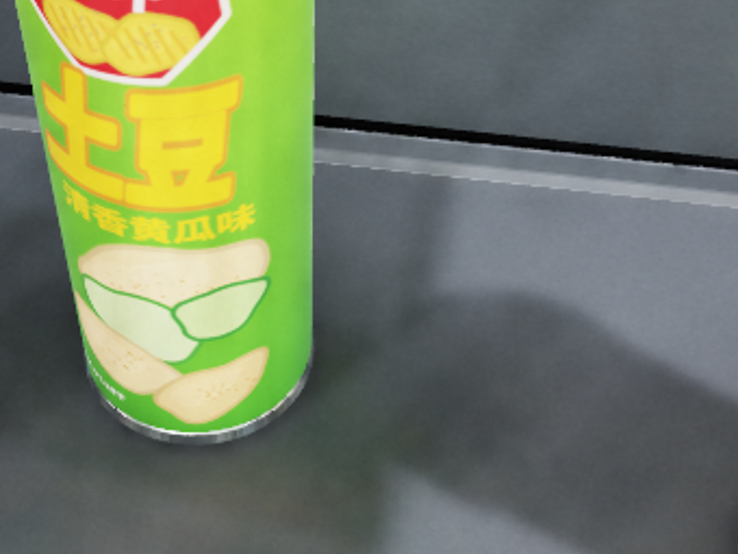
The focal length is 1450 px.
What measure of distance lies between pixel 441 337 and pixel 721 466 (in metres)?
0.089

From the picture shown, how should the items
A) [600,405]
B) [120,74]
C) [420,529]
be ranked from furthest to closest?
1. [600,405]
2. [420,529]
3. [120,74]

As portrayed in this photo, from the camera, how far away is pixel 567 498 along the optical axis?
40.6 centimetres

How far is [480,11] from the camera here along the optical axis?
437 millimetres

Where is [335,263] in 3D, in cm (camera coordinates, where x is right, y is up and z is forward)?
(-1.1, 0.4, 45.6)

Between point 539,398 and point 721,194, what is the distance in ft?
0.338

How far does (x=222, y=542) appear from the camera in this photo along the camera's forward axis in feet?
1.288

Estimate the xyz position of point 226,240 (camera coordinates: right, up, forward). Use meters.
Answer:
(-0.034, 0.009, 0.347)

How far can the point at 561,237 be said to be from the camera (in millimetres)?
466

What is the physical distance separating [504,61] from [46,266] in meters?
0.156

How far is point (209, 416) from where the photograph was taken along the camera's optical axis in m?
0.401

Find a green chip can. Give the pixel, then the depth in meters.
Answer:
[218,124], 0.317 meters

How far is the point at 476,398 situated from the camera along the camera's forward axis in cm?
42.6

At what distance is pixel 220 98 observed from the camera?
311mm

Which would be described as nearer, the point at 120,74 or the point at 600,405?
the point at 120,74

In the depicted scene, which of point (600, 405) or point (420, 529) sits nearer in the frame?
point (420, 529)

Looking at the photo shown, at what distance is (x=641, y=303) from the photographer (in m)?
0.451

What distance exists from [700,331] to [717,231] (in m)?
0.042
